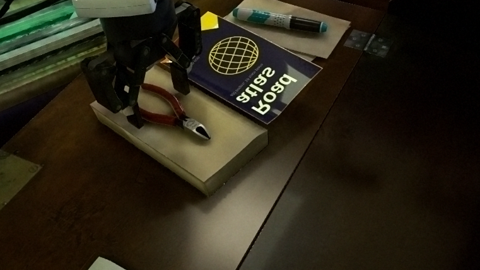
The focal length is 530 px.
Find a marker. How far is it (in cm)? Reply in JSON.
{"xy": [270, 21], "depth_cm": 75.4}
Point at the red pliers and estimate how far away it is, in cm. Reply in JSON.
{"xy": [191, 125], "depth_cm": 59.5}
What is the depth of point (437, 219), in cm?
56.4
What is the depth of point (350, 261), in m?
0.530
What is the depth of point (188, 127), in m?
0.593
